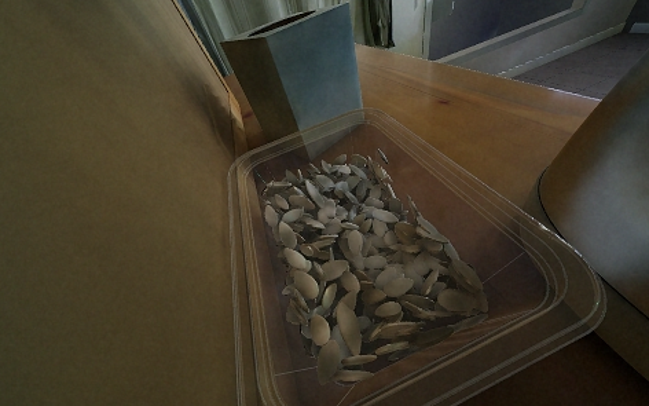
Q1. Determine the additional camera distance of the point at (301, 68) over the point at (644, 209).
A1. 0.147 meters

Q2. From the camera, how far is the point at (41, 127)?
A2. 0.065 meters

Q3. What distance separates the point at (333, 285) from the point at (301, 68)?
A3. 0.209 meters

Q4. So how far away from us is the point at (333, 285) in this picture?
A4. 0.131 meters

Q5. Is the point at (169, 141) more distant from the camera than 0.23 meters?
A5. no

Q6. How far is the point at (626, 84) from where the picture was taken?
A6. 0.083 meters

